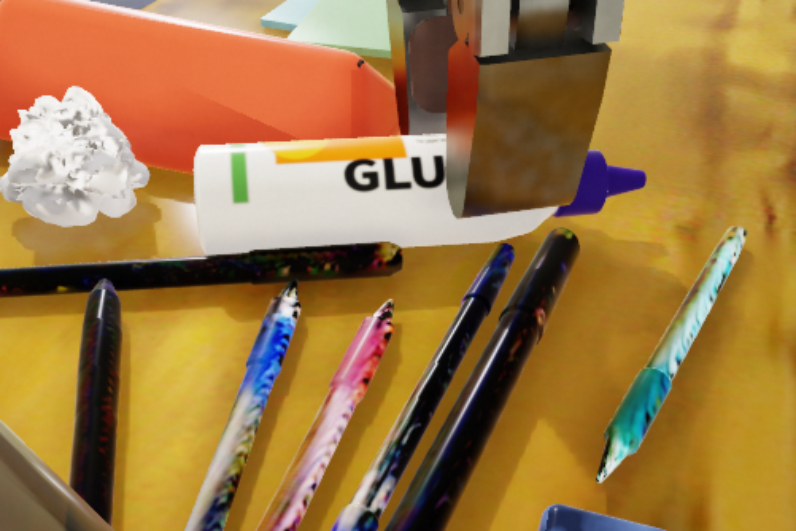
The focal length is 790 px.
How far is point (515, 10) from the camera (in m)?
0.190
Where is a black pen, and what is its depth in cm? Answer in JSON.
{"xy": [383, 482], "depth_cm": 18.9}
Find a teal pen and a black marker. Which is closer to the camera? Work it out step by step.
Teal pen: at (631, 436), depth ≈ 19.9 cm
Black marker: at (426, 527), depth ≈ 17.3 cm
Depths: 17.3 < 19.9
Closer to the camera: black marker
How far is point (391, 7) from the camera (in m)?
0.283
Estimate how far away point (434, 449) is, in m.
0.191
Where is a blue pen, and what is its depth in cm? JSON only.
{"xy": [248, 417], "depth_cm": 20.6}
